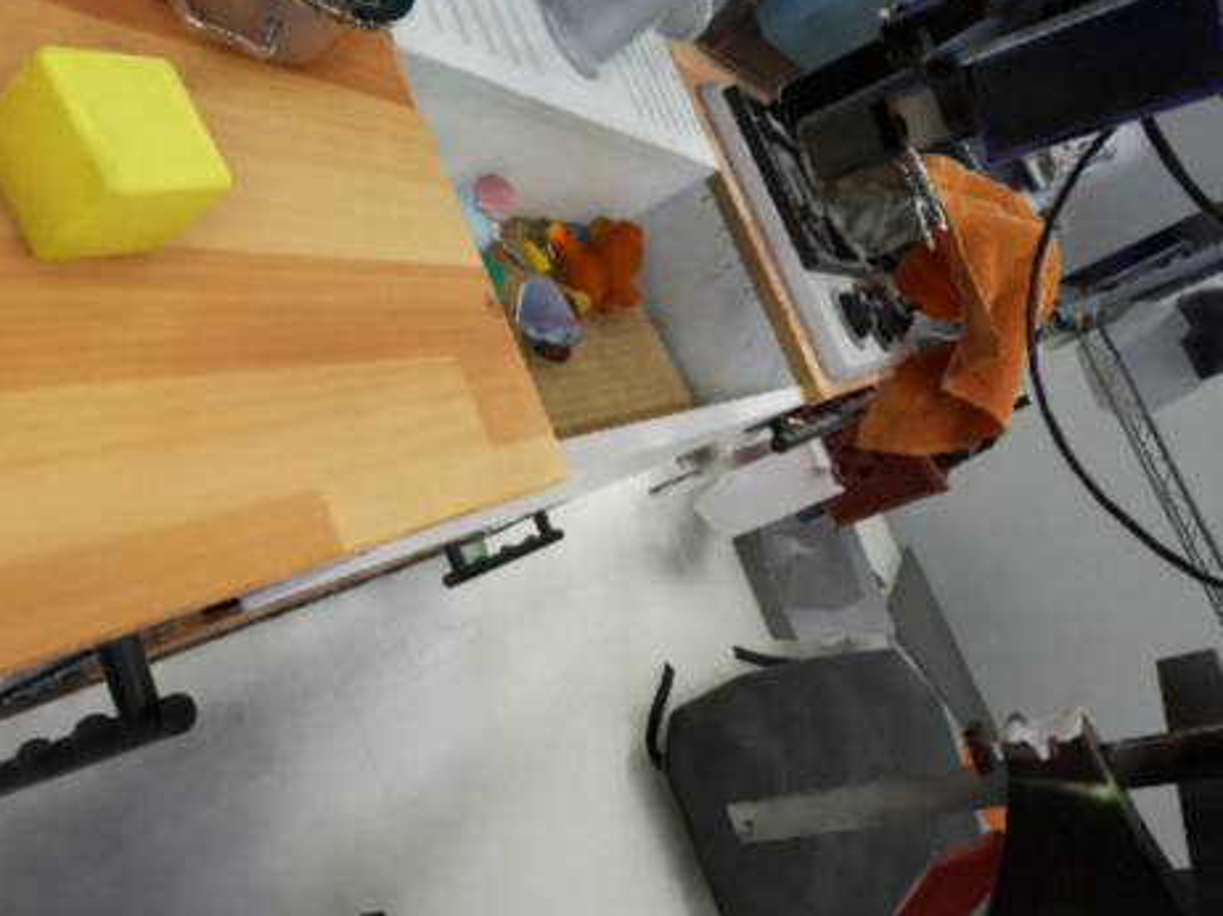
Teleop here, how wide is the yellow cube so I can set the jaws? (Unit: centimeters)

Maybe 3.9 cm.

please estimate depth for the grey faucet lever at (692, 17)
(Unit: centimeters)

I'd estimate 45.3 cm.

What depth does the camera see the orange plush toy at (604, 258) at? (Unit: centimeters)

Close to 54.6 cm.

